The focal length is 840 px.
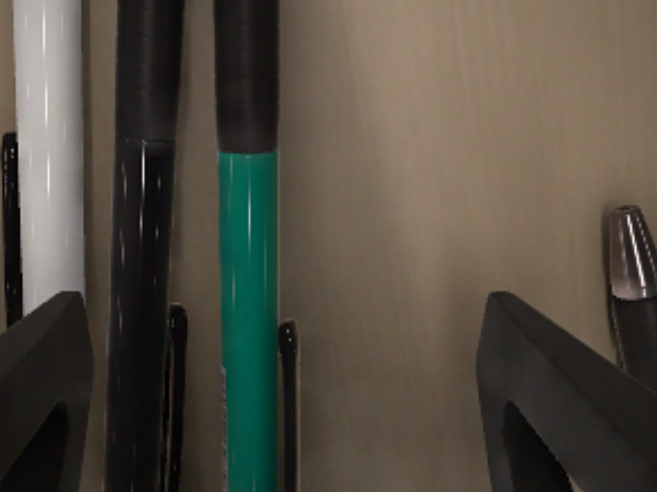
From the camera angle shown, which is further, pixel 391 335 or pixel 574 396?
pixel 391 335

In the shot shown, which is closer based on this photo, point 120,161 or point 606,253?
point 120,161

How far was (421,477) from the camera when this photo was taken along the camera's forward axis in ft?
0.549

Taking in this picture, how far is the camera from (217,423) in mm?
162

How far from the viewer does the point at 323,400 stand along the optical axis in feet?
0.530

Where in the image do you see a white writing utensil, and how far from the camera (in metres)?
(37, 249), 0.139 metres

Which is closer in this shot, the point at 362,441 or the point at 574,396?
the point at 574,396

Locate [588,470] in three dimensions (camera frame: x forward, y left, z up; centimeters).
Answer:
(7.9, -2.4, -2.1)

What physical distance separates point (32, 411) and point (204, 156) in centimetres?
6.9

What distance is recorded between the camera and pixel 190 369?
6.23 inches

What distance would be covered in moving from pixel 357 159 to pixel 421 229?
0.017 metres

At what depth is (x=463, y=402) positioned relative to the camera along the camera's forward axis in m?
0.164

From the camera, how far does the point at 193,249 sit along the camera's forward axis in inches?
5.98

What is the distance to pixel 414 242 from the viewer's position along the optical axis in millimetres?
154

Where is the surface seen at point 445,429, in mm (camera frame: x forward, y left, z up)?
(165, -23, -36)

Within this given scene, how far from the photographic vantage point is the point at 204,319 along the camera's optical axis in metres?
0.156

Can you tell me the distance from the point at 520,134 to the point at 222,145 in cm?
5.3

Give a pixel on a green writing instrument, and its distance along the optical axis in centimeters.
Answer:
(253,441), 15.1 centimeters
